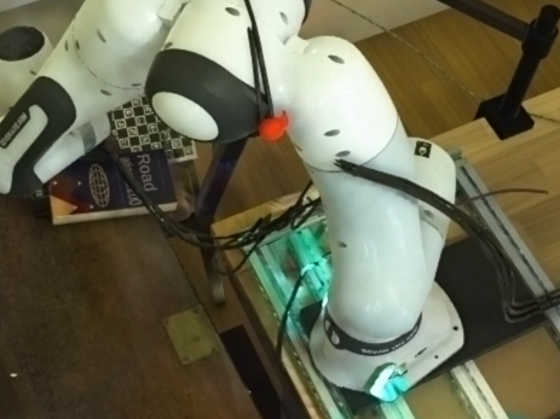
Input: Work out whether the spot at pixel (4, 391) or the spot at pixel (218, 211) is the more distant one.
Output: the spot at pixel (218, 211)
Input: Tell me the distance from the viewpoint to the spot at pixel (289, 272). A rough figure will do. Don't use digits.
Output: one hundred fifty-three centimetres
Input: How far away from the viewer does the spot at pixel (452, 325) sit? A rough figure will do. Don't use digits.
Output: one hundred forty-three centimetres
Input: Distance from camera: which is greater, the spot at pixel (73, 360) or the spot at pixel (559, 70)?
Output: the spot at pixel (559, 70)
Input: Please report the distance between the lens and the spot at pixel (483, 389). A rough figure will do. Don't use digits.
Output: one hundred forty-one centimetres
